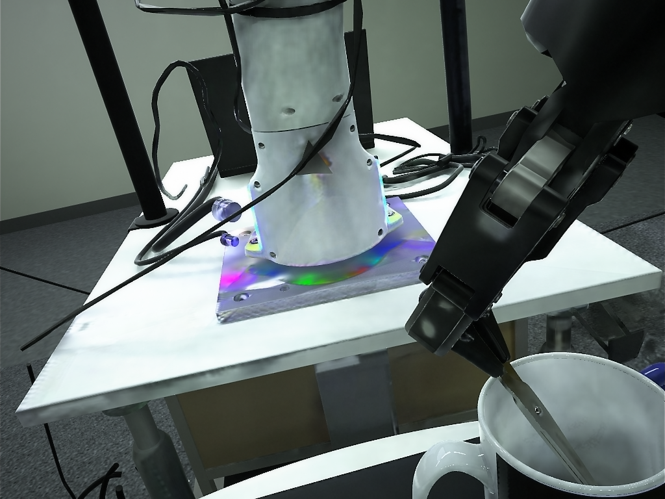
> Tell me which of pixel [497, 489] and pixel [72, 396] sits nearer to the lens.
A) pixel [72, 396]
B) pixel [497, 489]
B) pixel [497, 489]
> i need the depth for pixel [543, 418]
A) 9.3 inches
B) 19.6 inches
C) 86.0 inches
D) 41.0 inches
A) 9.3 inches
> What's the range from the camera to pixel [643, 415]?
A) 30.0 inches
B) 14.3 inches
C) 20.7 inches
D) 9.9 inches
D) 9.9 inches
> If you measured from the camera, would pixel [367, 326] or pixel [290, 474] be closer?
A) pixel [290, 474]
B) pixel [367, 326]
A) pixel [290, 474]
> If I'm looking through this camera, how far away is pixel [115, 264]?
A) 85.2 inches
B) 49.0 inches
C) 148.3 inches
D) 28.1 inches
D) 28.1 inches
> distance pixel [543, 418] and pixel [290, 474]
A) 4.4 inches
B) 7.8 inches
B) 7.8 inches
